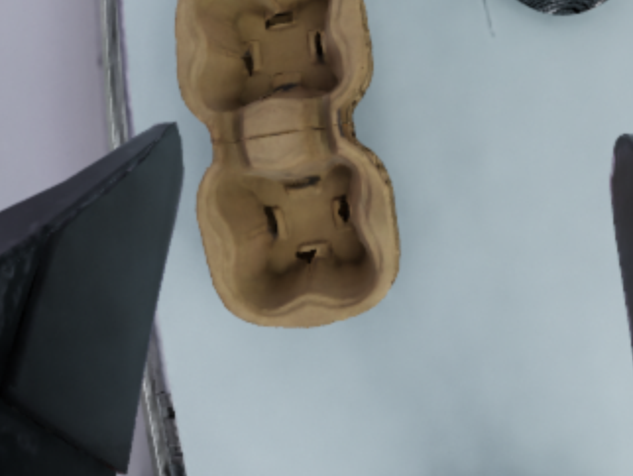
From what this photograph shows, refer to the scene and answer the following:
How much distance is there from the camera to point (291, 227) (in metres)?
0.460

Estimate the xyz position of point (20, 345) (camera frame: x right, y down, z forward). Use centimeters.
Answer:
(-3.8, 1.4, 9.3)

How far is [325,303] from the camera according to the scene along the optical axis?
16.62 inches

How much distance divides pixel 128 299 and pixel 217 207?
0.969 feet

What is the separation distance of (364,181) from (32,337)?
0.320 metres

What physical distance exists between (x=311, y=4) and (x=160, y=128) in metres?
0.320

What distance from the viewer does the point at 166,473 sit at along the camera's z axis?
1.944 ft

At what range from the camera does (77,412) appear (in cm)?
11.1

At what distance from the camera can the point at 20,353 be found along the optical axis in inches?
3.64

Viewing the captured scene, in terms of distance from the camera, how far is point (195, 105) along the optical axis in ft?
1.370

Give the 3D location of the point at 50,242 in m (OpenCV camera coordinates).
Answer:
(-0.036, 0.001, 0.100)

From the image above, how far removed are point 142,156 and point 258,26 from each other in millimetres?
338

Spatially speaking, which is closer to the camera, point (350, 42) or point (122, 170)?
point (122, 170)

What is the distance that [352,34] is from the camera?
39.7 centimetres

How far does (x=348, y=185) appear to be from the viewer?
44.7cm
